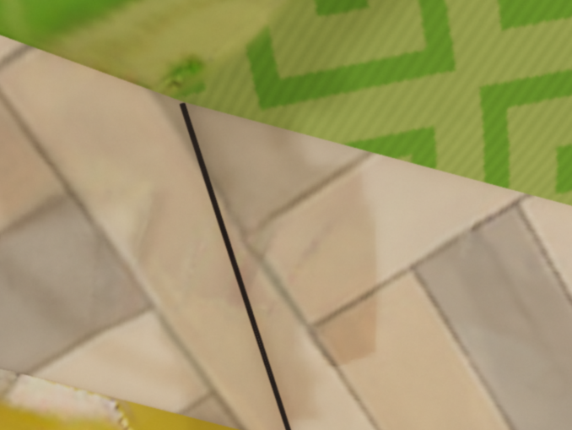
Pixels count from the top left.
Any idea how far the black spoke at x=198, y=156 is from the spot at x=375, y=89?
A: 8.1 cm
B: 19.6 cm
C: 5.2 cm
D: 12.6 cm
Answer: A
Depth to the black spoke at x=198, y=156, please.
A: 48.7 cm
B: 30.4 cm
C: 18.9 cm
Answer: C
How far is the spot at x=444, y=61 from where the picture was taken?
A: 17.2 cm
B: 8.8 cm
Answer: A
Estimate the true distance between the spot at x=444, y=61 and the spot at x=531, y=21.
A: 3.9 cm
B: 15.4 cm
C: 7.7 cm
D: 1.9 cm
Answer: A
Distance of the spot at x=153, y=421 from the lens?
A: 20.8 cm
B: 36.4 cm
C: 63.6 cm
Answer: A
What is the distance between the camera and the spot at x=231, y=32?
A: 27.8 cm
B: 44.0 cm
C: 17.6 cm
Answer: C
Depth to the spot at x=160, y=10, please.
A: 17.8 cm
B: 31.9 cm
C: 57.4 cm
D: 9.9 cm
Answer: A
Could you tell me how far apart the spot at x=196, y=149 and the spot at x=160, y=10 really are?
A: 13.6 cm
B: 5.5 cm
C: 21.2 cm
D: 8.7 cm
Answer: B
